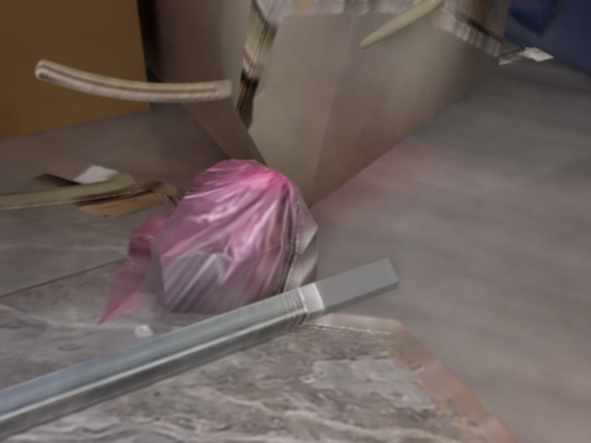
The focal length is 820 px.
Operator: Range to the pink plastic bag located at column 268, row 226, in centimetres?
Robot: about 70.2 centimeters
Operator: Range to the gray metal rail located at column 85, row 385, in centimetres?
Robot: about 63.9 centimeters
Operator: Range to the point at column 305, row 54, in centimetres?
Robot: about 81.4 centimeters
